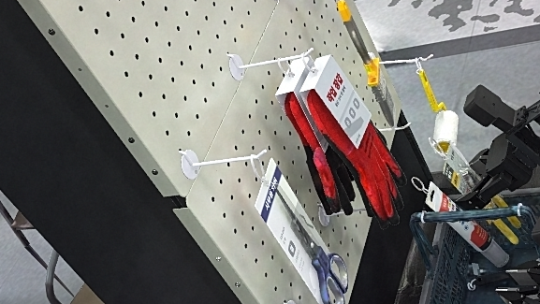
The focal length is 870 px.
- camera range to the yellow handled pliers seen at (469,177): 140cm
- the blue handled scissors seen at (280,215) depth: 100cm
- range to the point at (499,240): 162cm
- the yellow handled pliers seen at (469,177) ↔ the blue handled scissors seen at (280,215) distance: 50cm
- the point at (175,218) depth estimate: 106cm
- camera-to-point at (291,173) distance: 120cm
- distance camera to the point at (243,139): 111cm
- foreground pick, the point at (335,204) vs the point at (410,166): The point at (335,204)
